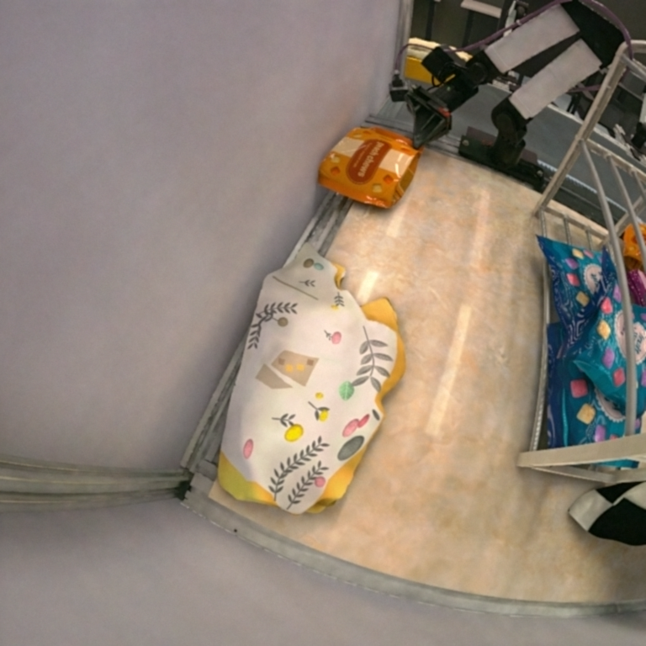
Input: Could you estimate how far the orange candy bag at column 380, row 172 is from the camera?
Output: Looks like 18.9 inches.
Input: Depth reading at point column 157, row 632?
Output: Point column 157, row 632 sits about 4.0 inches away.
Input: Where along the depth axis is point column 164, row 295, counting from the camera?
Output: 10.7 inches or so.
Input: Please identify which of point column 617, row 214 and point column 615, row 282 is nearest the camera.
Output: It's point column 615, row 282.
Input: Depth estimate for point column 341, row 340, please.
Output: Approximately 15.3 inches.
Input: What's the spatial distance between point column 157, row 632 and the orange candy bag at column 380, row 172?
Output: approx 23.4 inches
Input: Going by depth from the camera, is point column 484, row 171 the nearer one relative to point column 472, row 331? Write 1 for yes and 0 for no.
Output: 0
